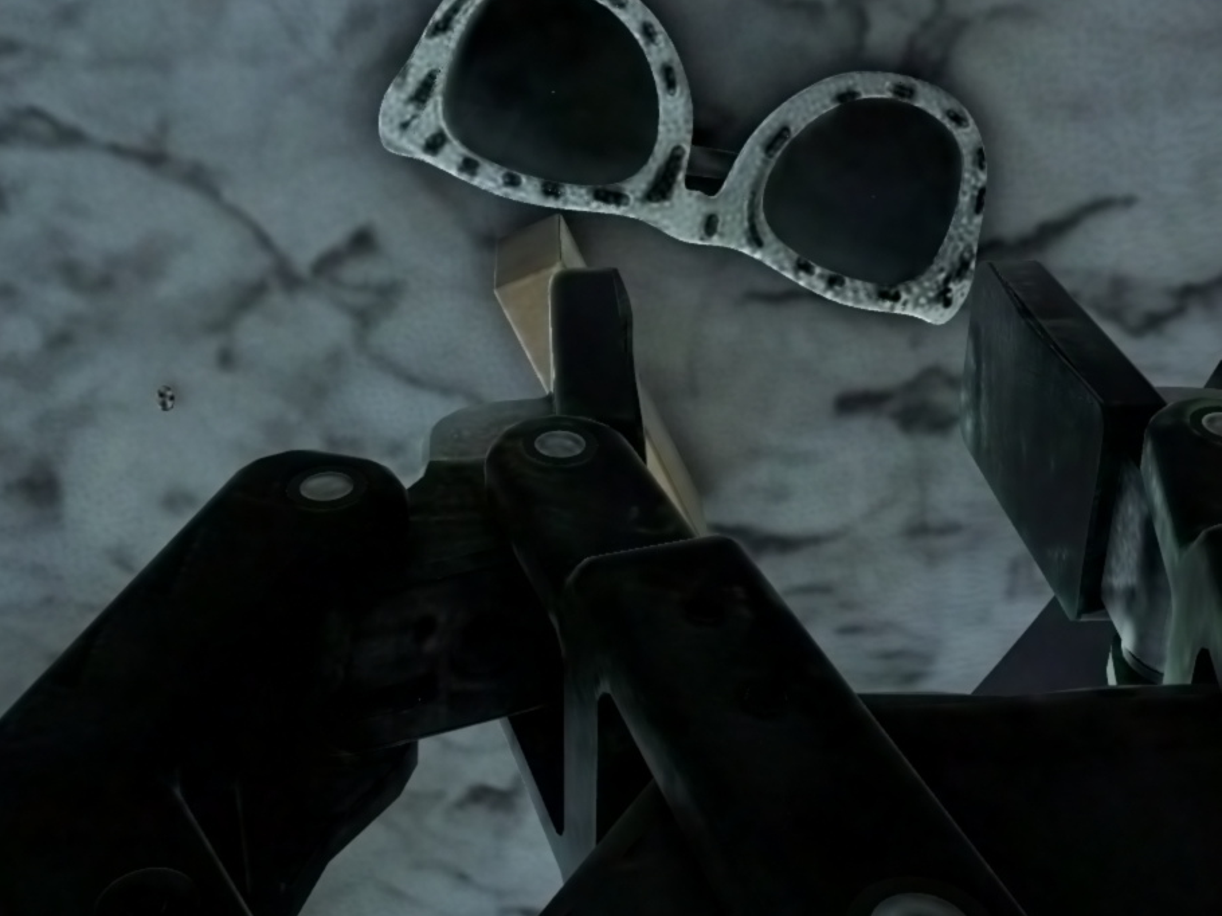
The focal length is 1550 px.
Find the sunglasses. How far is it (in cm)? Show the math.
Location: (831, 243)
Edges: (420, 38), (980, 229)
Span in the image = sqrt((980 - 420)**2 + (229 - 38)**2) = 592 px
Actual span ~ 11.4 cm
Distance = focal length * actual span / span in the image = 1550 * 11.4 / 592 = 29.8 cm
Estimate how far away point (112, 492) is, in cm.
33.9
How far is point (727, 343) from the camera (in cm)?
32.3
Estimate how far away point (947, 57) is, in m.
0.30
